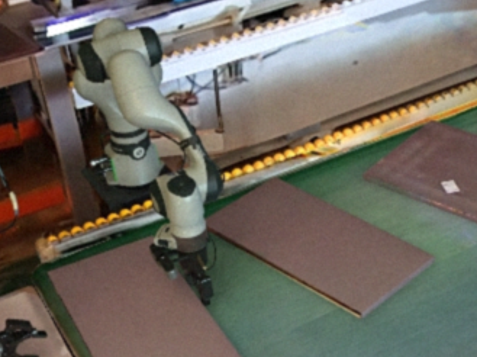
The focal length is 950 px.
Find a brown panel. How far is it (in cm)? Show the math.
Location: (158, 338)
Edge pixels: (89, 353), (195, 296)
Apparent span = sqrt((195 - 89)**2 + (353 - 296)**2) = 120 px
True span ~ 30.7 cm
Distance = focal length * true span / apparent span = 950 * 30.7 / 120 = 243.0 cm
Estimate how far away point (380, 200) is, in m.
2.803
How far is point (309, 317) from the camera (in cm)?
240.7
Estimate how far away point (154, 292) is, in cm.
247.4
